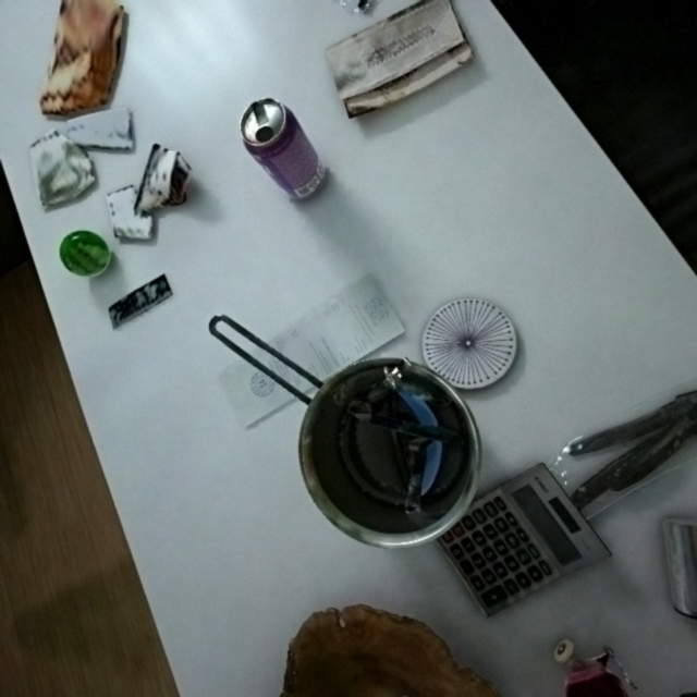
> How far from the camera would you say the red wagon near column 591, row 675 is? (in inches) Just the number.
14.6
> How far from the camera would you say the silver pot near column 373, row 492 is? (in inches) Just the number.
19.4
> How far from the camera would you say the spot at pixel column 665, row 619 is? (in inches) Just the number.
16.0
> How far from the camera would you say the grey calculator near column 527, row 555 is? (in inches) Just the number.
16.9
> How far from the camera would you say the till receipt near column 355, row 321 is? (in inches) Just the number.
20.7
